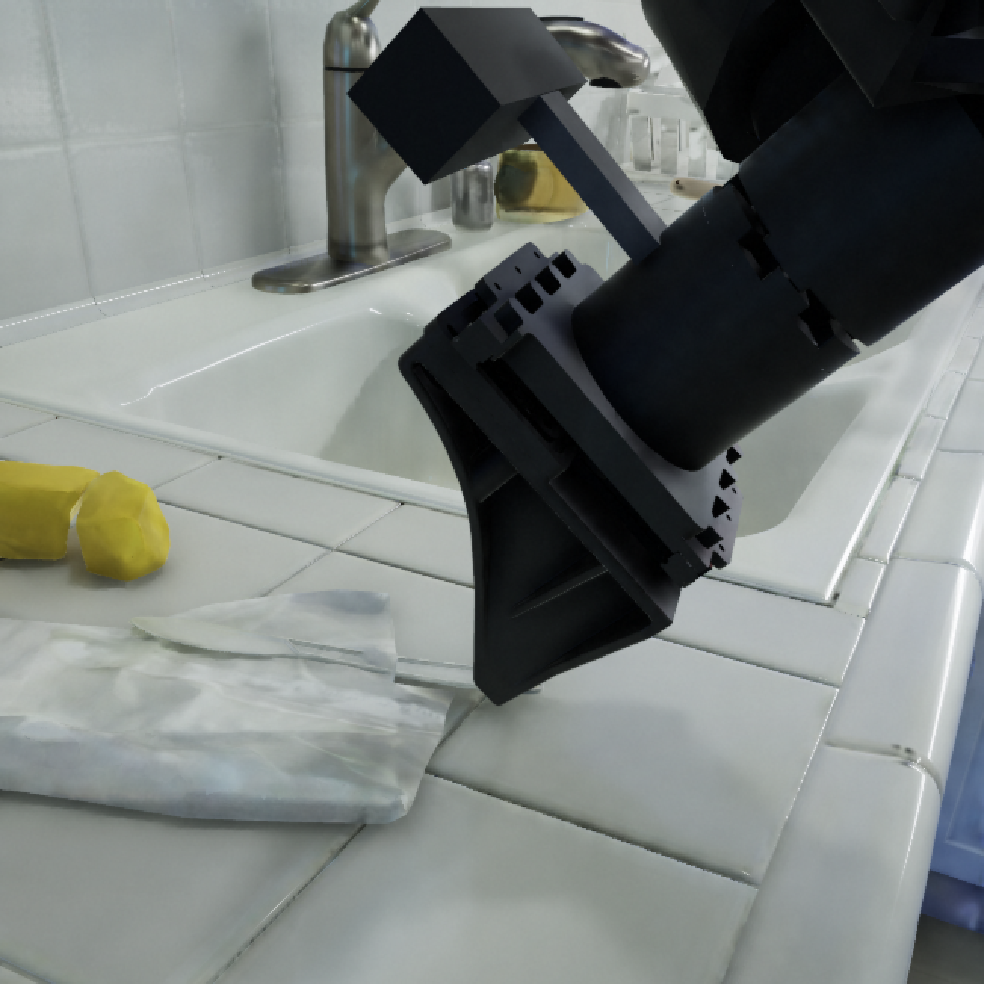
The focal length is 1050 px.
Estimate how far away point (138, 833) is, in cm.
29.7
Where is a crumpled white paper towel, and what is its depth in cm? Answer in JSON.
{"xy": [345, 748], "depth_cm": 32.0}
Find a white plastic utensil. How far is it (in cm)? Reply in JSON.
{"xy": [293, 650], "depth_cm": 37.4}
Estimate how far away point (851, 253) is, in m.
0.239
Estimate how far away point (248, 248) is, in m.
0.887
